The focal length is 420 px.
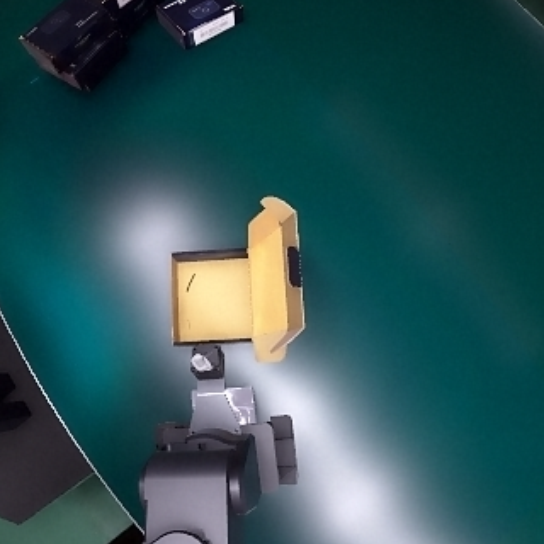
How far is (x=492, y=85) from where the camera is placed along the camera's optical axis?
1.924 ft

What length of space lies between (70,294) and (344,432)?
383mm

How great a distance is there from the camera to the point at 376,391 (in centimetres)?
48.5

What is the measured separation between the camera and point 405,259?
52.0 centimetres

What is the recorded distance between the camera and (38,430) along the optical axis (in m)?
1.025

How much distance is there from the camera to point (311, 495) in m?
0.457

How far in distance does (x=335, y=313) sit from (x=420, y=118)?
316 millimetres

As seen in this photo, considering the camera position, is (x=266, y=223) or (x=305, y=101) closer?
(x=266, y=223)

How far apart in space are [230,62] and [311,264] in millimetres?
333

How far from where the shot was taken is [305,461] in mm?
466

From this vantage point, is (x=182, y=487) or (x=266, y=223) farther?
(x=266, y=223)

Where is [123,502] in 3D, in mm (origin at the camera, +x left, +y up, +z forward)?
(189, -282, 451)

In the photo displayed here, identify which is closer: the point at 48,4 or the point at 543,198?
the point at 543,198

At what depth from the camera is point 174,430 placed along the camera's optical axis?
36.0 cm

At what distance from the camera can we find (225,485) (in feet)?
0.810

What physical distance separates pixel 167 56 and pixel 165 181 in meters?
0.218

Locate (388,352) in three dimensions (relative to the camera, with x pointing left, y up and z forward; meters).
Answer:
(-0.141, -0.098, 0.495)
